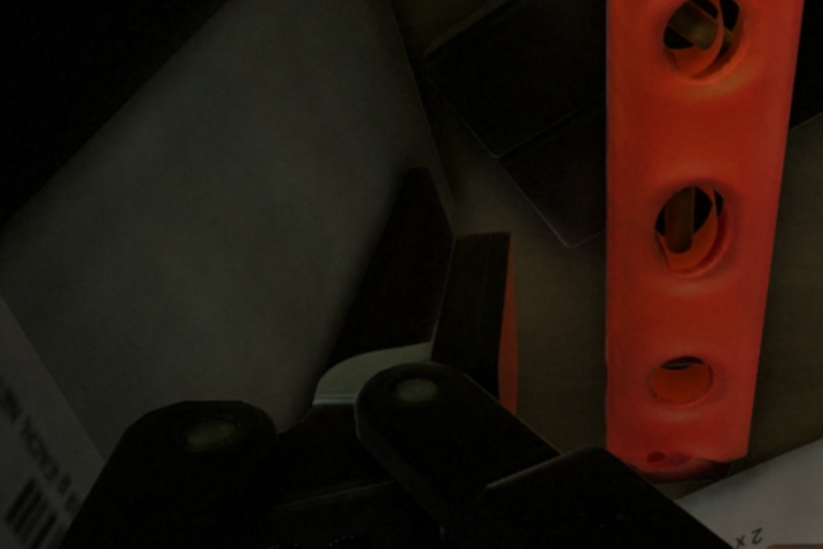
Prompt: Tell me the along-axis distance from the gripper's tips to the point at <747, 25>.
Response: 10 centimeters

